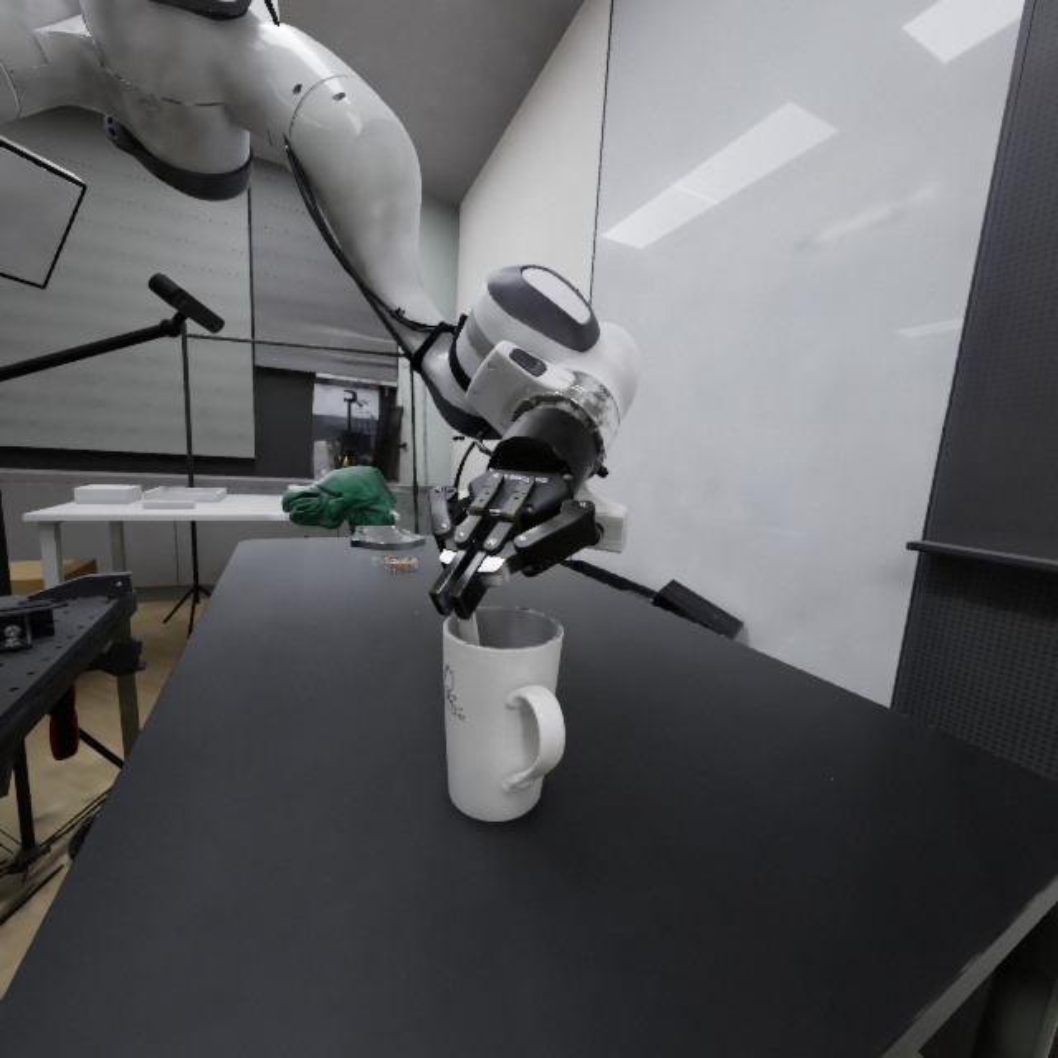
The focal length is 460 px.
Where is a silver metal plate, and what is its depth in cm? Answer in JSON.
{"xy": [362, 538], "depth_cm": 119.5}
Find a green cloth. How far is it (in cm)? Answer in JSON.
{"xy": [374, 501], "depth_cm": 197.2}
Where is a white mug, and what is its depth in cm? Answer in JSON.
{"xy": [490, 777], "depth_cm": 30.5}
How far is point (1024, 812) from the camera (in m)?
0.353
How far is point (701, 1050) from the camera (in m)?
0.197
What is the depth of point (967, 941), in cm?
25.1
